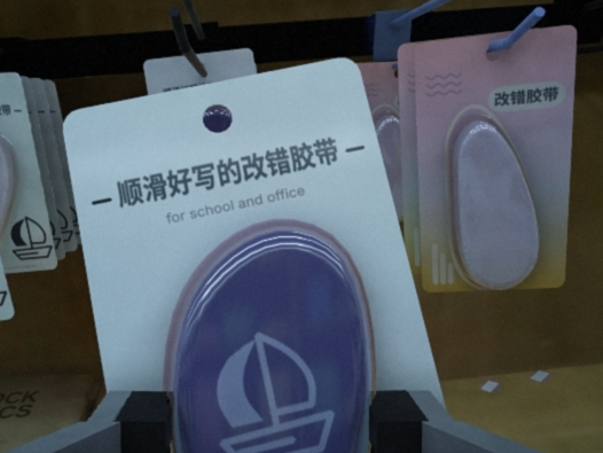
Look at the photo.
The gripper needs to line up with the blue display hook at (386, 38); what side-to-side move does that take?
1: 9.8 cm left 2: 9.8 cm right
2: 9.8 cm right

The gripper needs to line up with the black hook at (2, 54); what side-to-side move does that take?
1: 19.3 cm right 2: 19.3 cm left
2: 19.3 cm left

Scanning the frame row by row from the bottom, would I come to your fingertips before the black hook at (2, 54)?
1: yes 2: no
1: yes

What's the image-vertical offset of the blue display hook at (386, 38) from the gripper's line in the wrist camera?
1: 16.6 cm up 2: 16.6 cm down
1: 16.6 cm up

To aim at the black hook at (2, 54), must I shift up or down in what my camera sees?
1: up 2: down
1: up

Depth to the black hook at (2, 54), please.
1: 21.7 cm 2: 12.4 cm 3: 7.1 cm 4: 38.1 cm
4: 38.1 cm

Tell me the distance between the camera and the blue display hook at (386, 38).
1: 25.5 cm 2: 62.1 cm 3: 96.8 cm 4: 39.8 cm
4: 39.8 cm

